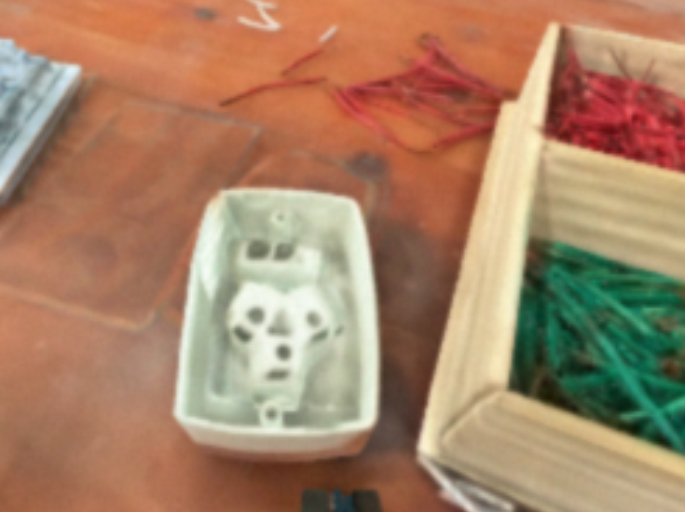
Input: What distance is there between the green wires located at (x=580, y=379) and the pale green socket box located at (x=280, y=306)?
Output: Around 3.7in, point to point.
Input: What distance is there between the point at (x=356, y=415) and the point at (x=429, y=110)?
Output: Around 6.7in, point to point.
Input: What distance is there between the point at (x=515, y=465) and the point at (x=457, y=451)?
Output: Around 0.6in, point to point.
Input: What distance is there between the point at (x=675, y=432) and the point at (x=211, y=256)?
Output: Around 5.7in, point to point.
